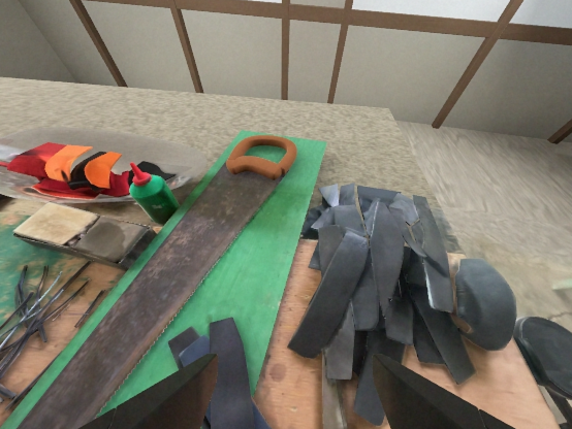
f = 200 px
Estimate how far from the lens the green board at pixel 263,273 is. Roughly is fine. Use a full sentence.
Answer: The camera sees the green board at pixel 263,273 at a depth of 30 cm.
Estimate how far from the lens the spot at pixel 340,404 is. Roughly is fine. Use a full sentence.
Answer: The camera sees the spot at pixel 340,404 at a depth of 22 cm.
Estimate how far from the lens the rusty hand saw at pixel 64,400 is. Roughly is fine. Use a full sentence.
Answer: The camera sees the rusty hand saw at pixel 64,400 at a depth of 22 cm.
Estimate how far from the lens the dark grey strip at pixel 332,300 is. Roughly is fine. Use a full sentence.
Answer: The camera sees the dark grey strip at pixel 332,300 at a depth of 24 cm.
